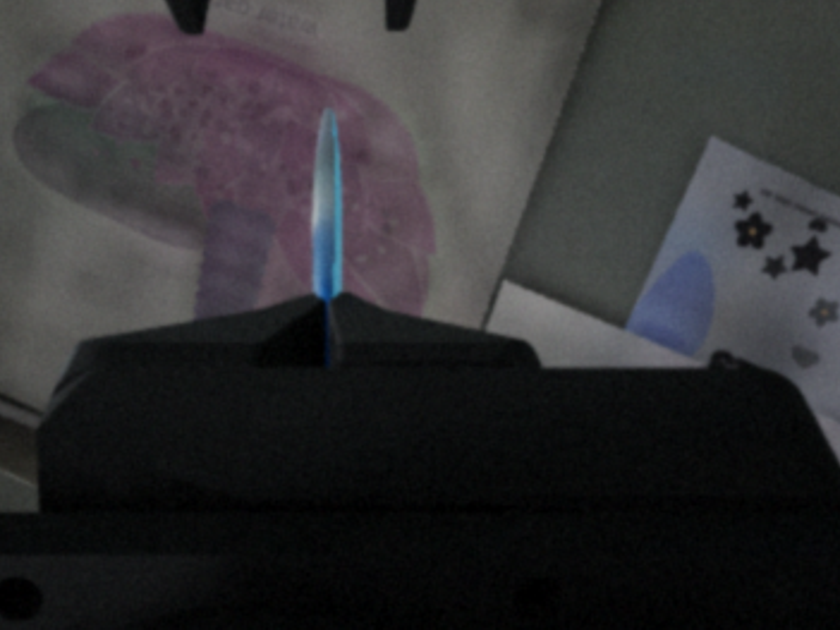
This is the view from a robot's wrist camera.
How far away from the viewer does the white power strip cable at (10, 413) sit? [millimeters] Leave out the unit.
616
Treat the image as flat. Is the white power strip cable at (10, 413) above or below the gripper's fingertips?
below
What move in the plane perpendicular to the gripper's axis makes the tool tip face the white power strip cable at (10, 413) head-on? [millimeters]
left by 149; down by 210
